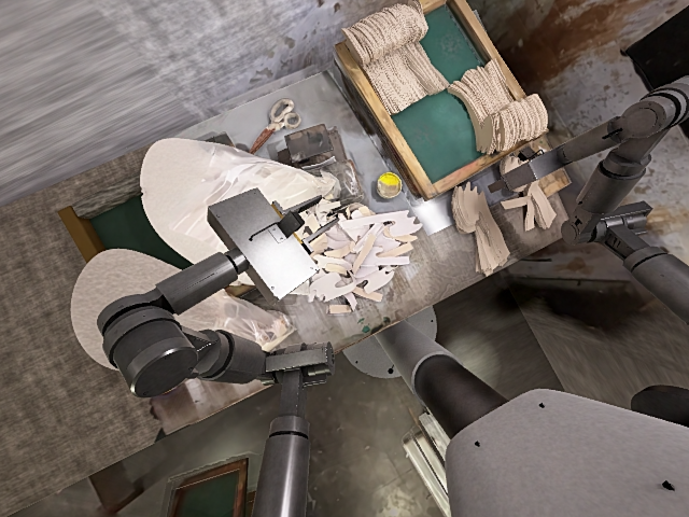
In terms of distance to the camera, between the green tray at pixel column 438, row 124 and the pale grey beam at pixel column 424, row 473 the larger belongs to the pale grey beam.
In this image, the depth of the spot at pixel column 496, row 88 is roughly 0.748m.
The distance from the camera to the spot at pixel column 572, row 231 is 0.649m.
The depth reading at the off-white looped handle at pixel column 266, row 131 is 0.752m.
